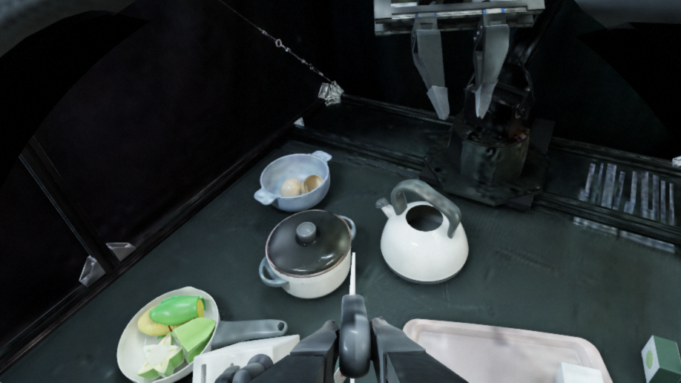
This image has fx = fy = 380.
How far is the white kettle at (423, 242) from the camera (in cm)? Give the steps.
Real size ≈ 14.4 cm
Opposite edges: (409, 179), (433, 284)
Size in pixels = √((433 − 409)² + (284 − 179)²) = 108 px
Depth = focal length × real size / size in pixels = 380 × 14.4 / 108 = 50.7 cm
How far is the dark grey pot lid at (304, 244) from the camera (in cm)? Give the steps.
Real size ≈ 11.7 cm
Opposite edges: (267, 257), (350, 230)
Size in pixels = √((350 − 267)² + (257 − 230)²) = 87 px
Depth = focal length × real size / size in pixels = 380 × 11.7 / 87 = 51.1 cm
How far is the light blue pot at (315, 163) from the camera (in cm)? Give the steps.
Real size ≈ 12.1 cm
Opposite edges: (260, 177), (329, 183)
Size in pixels = √((329 − 260)² + (183 − 177)²) = 69 px
Depth = focal length × real size / size in pixels = 380 × 12.1 / 69 = 66.6 cm
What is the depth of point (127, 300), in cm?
54.5
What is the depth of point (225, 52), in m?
0.684
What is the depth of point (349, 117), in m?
0.912
